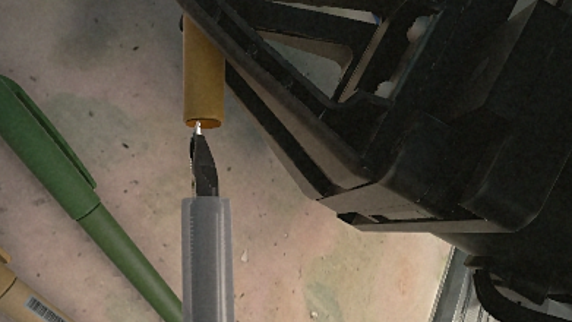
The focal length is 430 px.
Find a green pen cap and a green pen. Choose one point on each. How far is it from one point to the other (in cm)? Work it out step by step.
Green pen cap: at (73, 193), depth ≈ 15.4 cm
Green pen: at (123, 258), depth ≈ 16.7 cm
Offset in the image plane ≈ 2.9 cm
Depth offset = 16.7 - 15.4 = 1.3 cm
Total distance = sqrt(offset in the image plane^2 + depth offset^2) = sqrt(2.9^2 + 1.3^2) = 3.2 cm
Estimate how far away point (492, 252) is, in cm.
13.1
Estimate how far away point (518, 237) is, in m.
0.122
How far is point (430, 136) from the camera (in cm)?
10.0
